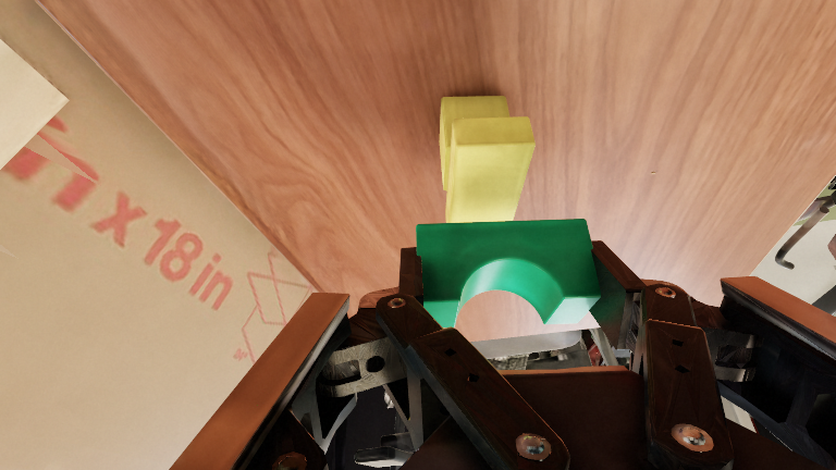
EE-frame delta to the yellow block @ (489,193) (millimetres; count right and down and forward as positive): -1, -21, 21
